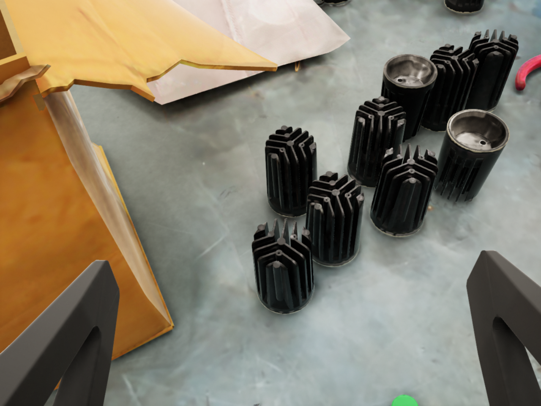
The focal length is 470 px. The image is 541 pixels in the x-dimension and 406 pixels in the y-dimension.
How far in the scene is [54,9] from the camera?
23.6cm

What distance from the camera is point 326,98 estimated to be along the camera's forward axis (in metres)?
0.536

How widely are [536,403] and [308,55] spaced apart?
1.685 ft

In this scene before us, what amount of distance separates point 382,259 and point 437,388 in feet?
0.369

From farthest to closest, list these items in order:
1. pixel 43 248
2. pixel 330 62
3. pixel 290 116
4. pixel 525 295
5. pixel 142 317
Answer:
pixel 330 62 > pixel 290 116 > pixel 142 317 > pixel 43 248 > pixel 525 295

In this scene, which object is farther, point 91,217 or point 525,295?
point 91,217

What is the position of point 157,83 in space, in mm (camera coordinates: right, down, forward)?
(-128, -135, 531)

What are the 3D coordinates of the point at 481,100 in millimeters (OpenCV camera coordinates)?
(220, -107, 489)

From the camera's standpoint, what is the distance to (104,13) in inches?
10.10

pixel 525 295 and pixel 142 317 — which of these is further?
pixel 142 317

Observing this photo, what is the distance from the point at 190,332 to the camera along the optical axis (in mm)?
384

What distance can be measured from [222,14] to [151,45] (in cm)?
33.4

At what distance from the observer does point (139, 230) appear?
1.462ft

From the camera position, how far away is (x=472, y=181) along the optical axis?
43.4 cm

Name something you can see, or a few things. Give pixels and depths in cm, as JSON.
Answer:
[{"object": "heat sink", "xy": [333, 234], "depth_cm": 37.0}, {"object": "red pliers", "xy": [520, 80], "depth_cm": 51.6}]

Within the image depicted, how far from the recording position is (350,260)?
0.410 meters

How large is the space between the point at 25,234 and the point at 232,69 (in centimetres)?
14.4

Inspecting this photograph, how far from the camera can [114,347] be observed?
360 mm
